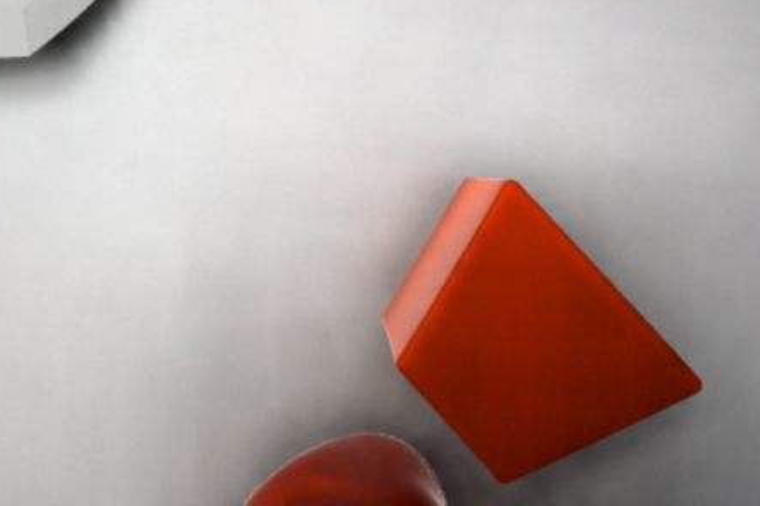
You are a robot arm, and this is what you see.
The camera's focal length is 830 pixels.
Edge to edge, how wide is the red block near (520, 343)? 1.2 in.
what is distance of the red block near (520, 343) to the camera 4.7 in.
